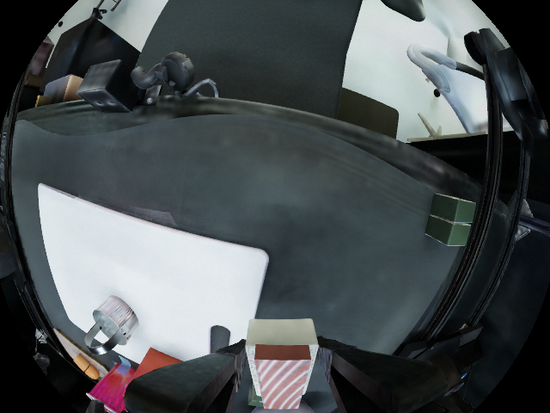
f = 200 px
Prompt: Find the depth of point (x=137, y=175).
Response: 145 mm

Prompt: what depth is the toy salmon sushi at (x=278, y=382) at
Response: 75 mm

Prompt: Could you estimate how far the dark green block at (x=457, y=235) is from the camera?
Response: 124 mm

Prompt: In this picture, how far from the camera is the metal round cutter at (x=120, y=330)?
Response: 137 mm

